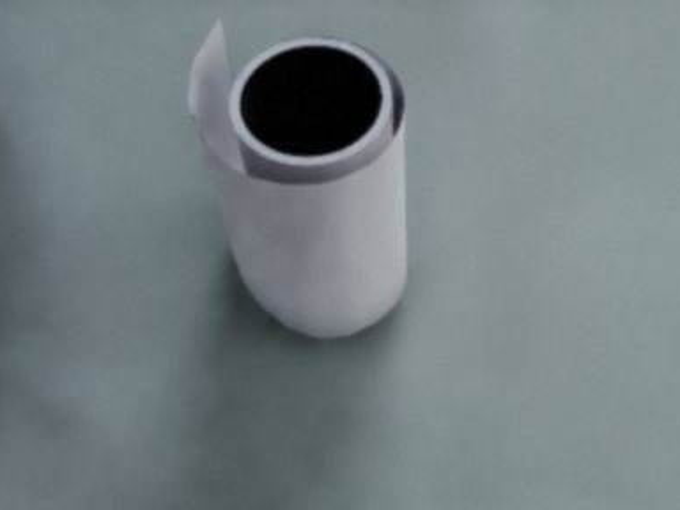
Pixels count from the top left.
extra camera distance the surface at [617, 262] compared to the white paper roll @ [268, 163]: 49 mm
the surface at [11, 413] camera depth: 198 mm
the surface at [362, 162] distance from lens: 158 mm
